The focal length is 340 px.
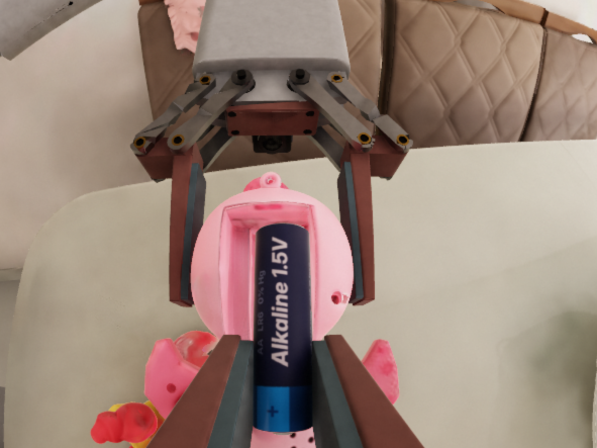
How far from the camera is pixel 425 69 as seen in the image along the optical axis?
1.909ft

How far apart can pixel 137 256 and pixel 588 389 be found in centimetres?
53.2

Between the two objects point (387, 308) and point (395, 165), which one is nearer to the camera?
point (395, 165)

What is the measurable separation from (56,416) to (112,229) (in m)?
0.218

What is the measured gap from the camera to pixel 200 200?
0.145 metres

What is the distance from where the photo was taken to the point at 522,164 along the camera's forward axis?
0.457 meters

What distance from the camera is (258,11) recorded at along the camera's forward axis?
164 mm

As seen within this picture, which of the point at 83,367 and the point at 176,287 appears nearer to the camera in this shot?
the point at 176,287

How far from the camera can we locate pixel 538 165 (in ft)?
1.509

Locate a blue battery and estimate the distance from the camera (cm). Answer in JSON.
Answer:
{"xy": [285, 367], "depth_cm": 6.8}

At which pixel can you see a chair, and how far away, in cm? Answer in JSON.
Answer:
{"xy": [588, 81], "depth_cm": 66.1}

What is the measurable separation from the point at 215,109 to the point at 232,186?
255mm

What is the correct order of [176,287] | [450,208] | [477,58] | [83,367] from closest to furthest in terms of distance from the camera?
[176,287] → [83,367] → [450,208] → [477,58]

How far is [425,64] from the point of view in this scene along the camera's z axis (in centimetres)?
57.5

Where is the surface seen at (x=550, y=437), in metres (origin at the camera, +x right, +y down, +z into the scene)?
(0.257, 0.216, 0.225)

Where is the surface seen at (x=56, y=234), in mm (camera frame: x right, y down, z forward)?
(-297, 15, 338)

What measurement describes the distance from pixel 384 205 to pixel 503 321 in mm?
192

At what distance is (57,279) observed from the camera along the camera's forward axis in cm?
30.4

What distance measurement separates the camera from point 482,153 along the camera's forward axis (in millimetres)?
463
